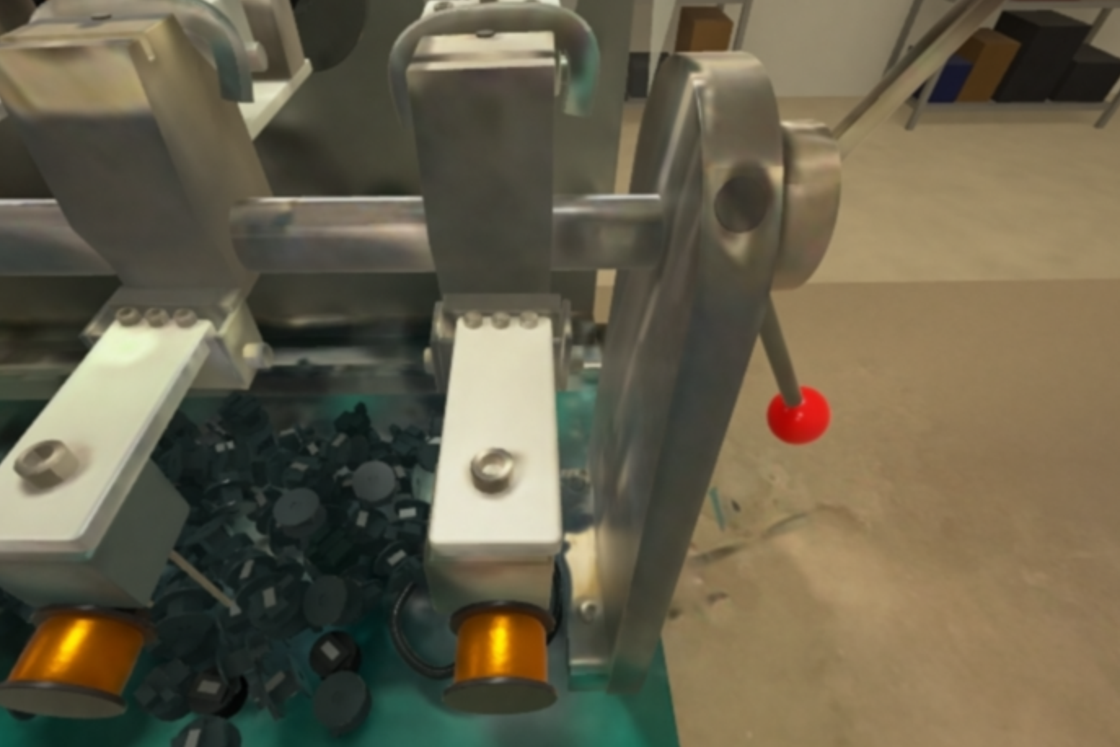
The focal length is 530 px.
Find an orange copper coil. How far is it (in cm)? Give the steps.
Location: (501, 649)
Edge pixels: (455, 657), (547, 657)
Apparent size = 547 - 455 = 92 px
Physical size: about 2.3 cm
Depth = focal length * physical size / apparent size = 530 * 2.3 / 92 = 13.2 cm
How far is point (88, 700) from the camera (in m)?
0.13
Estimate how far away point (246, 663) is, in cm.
33.8
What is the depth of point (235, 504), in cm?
38.2
